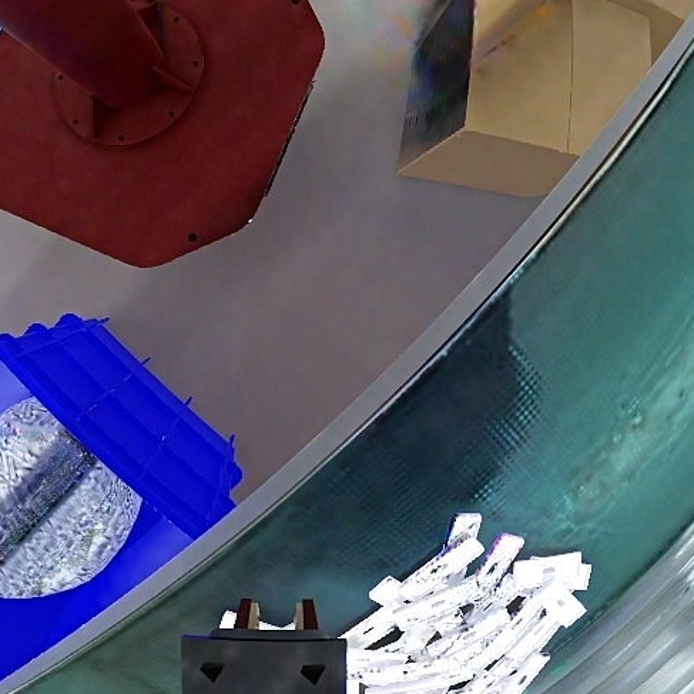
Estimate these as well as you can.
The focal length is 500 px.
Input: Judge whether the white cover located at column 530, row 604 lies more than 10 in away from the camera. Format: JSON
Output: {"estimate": false}
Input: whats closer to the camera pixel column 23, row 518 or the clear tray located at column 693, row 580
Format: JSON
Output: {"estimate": "clear tray located at column 693, row 580"}
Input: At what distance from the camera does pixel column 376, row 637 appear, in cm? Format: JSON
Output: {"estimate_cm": 18.7}
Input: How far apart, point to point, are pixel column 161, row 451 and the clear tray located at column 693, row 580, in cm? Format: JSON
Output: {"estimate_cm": 71.3}
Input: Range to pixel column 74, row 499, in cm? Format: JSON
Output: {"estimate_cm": 69.7}
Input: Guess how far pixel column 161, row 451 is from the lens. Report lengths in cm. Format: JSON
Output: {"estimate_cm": 73.1}
